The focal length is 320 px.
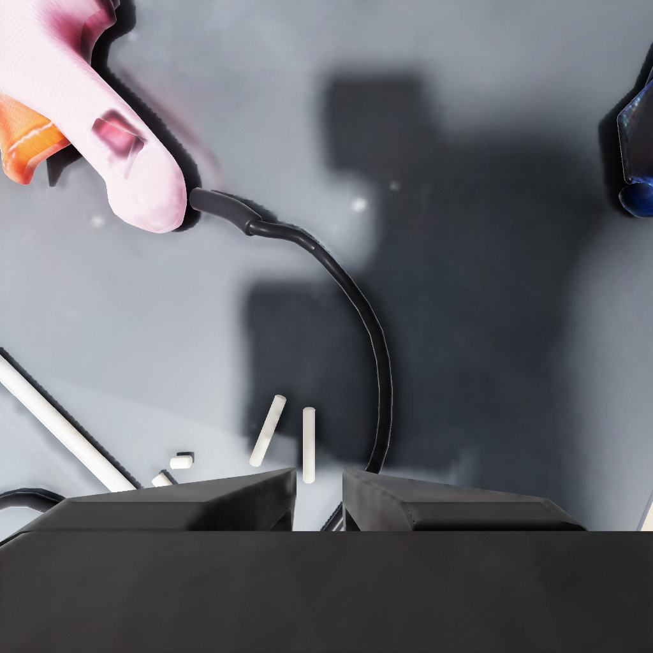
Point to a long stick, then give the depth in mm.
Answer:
(20, 393), 121 mm

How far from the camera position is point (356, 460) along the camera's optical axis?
125 millimetres

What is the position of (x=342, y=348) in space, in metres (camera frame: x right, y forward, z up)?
(0.006, 0.125, -0.009)

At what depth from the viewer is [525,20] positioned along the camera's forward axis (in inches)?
4.94

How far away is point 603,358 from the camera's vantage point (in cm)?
12.4

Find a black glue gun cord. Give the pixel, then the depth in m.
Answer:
(246, 220), 0.105 m

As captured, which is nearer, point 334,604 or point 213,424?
point 334,604

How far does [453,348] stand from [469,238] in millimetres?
44

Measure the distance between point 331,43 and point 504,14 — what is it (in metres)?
0.069

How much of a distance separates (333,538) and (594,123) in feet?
0.568

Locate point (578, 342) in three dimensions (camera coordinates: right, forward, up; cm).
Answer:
(9.9, 12.4, -0.6)

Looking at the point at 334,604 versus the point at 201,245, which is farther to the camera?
the point at 201,245

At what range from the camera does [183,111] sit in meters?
0.127

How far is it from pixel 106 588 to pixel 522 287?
142mm

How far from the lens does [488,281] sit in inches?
4.91

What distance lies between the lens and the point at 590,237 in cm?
12.4

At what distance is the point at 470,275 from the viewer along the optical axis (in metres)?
0.125

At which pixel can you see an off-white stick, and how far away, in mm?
(273, 418), 121 mm

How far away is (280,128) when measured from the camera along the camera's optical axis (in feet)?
0.414
